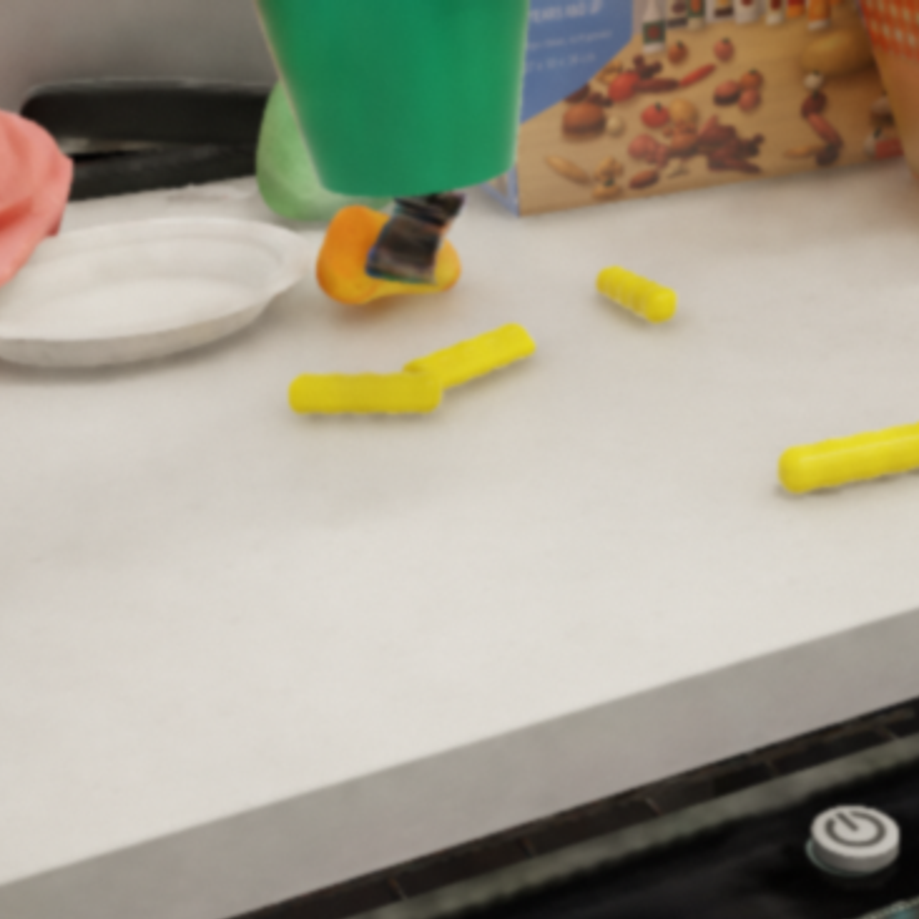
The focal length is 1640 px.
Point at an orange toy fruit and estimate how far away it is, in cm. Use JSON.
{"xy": [367, 247], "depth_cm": 61.4}
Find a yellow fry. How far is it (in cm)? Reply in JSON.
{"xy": [315, 397], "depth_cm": 53.5}
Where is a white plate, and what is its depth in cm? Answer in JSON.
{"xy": [43, 320], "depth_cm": 65.9}
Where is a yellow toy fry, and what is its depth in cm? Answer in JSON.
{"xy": [508, 347], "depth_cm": 56.1}
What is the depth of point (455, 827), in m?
0.36
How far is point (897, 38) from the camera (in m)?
0.70
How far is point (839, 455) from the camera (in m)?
0.45
